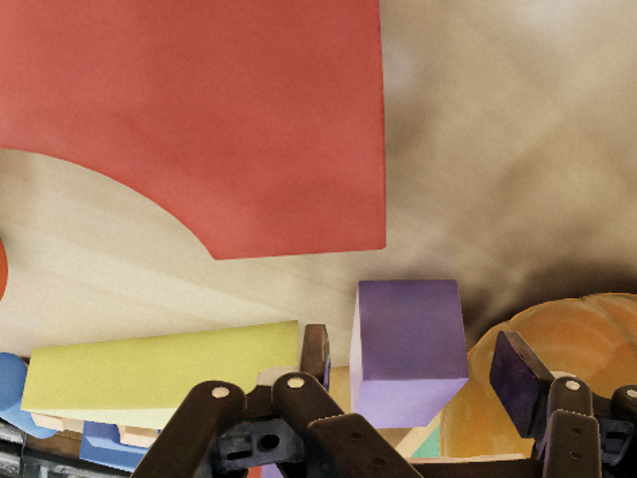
From the lens, the spot at (x=354, y=284) is about 17.4 centimeters away.
From the spot at (x=60, y=209) to the spot at (x=134, y=141) it is 9.0 centimeters.
From the lens, the spot at (x=60, y=209) is about 13.7 centimeters away.
The direct distance between the spot at (x=157, y=343) and the spot at (x=354, y=284) works out to 10.3 centimeters.
